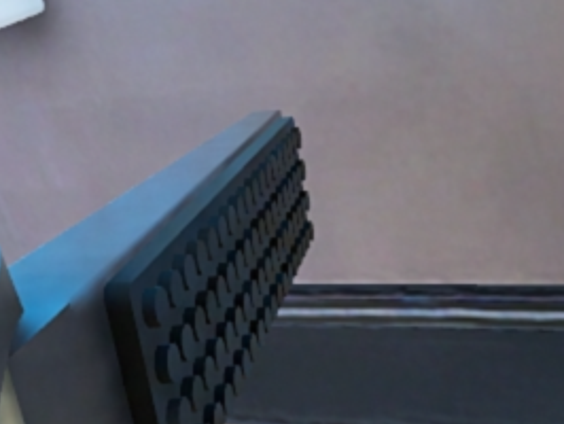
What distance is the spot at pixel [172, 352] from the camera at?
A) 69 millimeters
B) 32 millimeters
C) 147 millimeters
A
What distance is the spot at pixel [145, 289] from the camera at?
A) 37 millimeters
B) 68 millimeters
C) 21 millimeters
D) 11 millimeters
B
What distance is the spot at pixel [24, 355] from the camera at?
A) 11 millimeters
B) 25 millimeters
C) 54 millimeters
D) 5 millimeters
C
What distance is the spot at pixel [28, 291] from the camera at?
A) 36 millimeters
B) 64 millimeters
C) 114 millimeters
B
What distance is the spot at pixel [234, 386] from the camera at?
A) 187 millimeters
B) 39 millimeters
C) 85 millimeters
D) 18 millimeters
C
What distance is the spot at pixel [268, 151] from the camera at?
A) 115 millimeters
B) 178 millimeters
A
